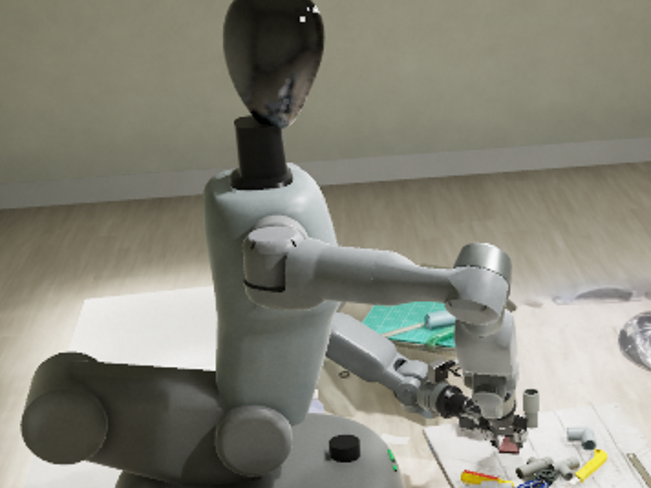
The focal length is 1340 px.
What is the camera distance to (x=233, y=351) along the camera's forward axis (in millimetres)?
2395

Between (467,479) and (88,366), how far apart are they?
0.731 m

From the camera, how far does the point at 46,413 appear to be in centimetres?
237.9

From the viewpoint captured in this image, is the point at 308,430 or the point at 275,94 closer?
the point at 275,94

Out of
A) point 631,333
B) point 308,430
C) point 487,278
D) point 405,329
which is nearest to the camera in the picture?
point 487,278

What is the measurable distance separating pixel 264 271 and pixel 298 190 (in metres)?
0.210

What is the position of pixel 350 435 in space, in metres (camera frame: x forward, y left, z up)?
(2.583, -0.047, -0.371)

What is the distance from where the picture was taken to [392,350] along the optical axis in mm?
2861

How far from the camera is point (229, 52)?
2.268 m

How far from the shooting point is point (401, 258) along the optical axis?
2.100 meters

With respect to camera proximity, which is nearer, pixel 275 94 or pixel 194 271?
pixel 275 94

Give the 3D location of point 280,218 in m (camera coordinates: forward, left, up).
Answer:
(2.259, 0.075, 0.043)

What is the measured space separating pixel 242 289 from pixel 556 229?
2.398 m

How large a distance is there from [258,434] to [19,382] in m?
1.406

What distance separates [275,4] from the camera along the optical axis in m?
2.234

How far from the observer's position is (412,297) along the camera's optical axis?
207.9 centimetres

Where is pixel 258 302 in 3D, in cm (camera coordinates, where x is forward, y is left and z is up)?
(218.9, 10.8, -9.5)

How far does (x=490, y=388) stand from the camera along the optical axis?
7.645 ft

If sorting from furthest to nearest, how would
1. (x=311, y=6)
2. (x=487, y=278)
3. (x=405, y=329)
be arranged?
(x=405, y=329) > (x=311, y=6) > (x=487, y=278)

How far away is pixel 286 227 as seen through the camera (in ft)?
7.269

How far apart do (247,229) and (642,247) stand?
233.4 cm

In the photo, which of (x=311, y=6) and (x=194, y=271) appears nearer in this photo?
(x=311, y=6)

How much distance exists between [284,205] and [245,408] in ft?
1.290
